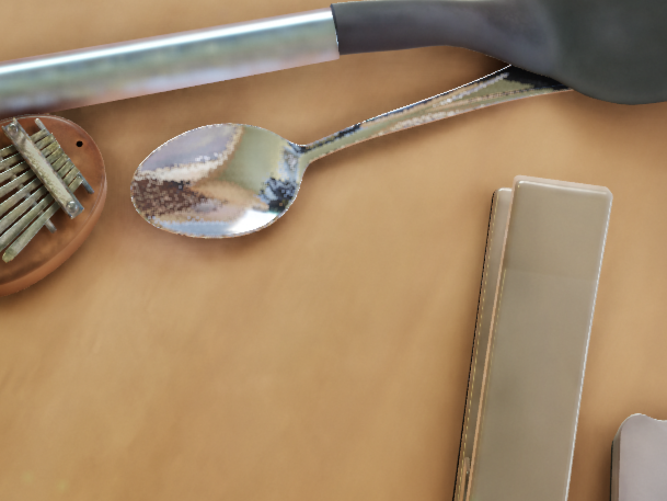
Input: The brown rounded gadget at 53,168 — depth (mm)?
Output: 866
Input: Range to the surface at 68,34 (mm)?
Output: 907
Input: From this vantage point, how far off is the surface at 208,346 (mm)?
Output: 875
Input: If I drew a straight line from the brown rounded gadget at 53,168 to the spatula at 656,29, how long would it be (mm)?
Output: 213
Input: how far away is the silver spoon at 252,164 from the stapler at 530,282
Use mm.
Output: 117
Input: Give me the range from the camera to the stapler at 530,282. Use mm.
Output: 832
